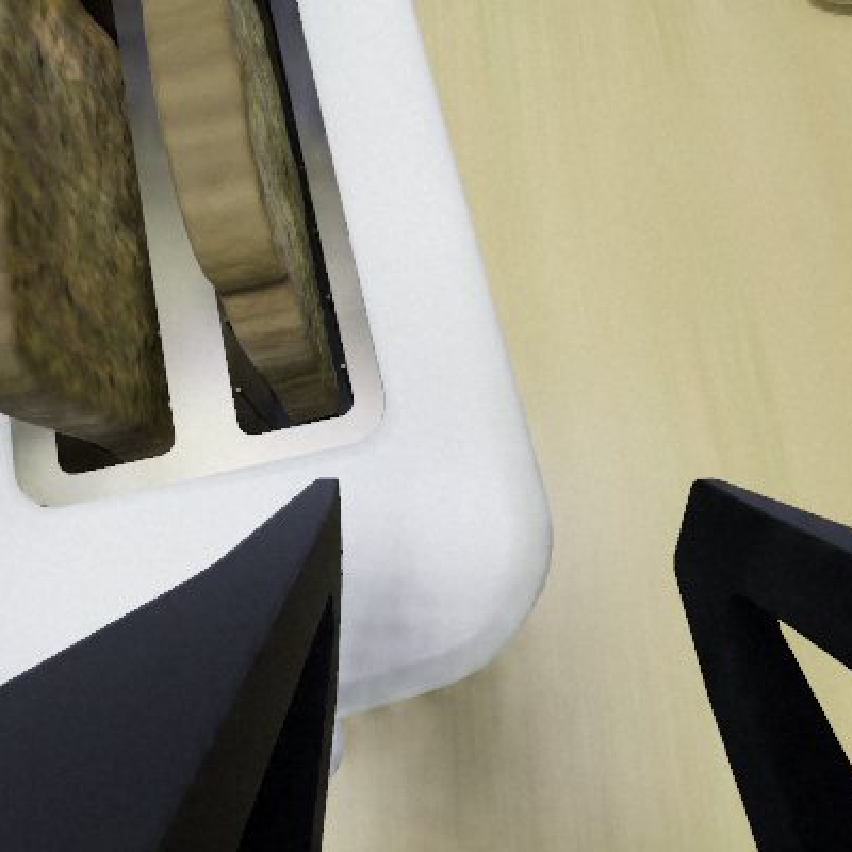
- remaining fingertip advance to the brown toast slice at <203, 90>: 54 millimeters
- sideways offset of the spot at pixel <233, 118> from fingertips: Left 41 millimeters
- the brown toast slice at <203, 90> lateral offset from jaws: Left 46 millimeters
